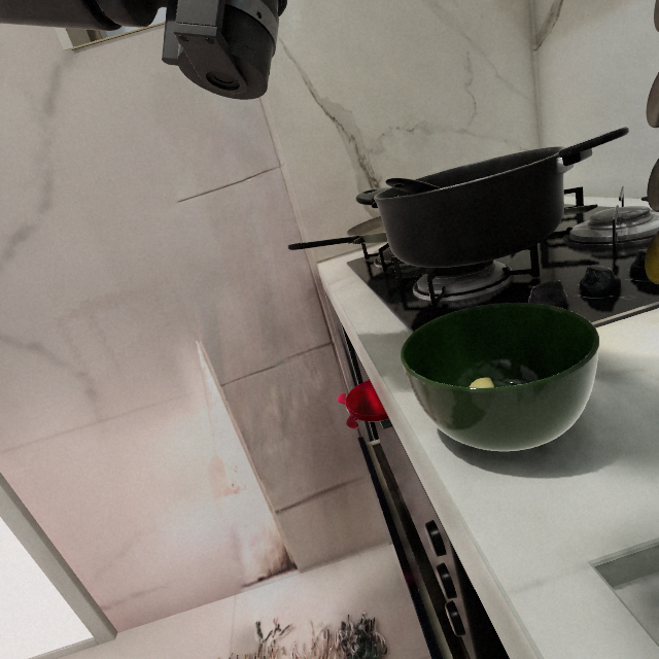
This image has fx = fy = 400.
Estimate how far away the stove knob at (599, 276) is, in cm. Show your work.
Actual span ~ 3.2 cm
Opposite edges: (599, 265), (599, 294)
Span in the image = 294 - 265 = 29 px
Distance = focal length * actual span / span in the image = 400 * 3.2 / 29 = 44.1 cm
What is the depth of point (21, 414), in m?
1.02
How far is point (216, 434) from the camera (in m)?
1.11
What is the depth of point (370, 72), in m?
0.86
